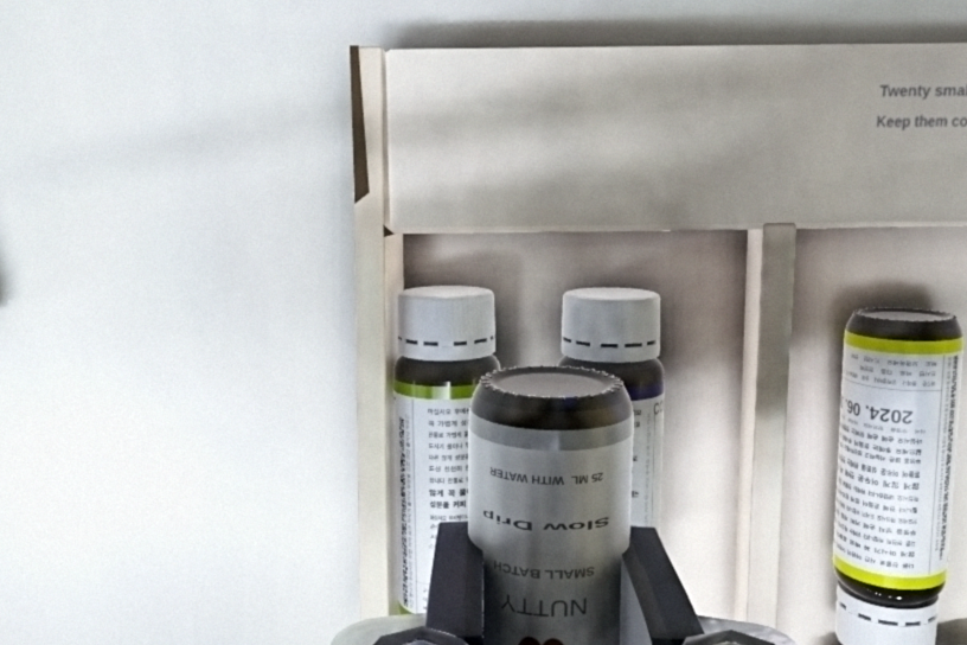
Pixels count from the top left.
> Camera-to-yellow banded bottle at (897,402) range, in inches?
It's about 7.9 in away.
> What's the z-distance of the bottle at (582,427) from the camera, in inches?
I'd estimate 5.0 in.
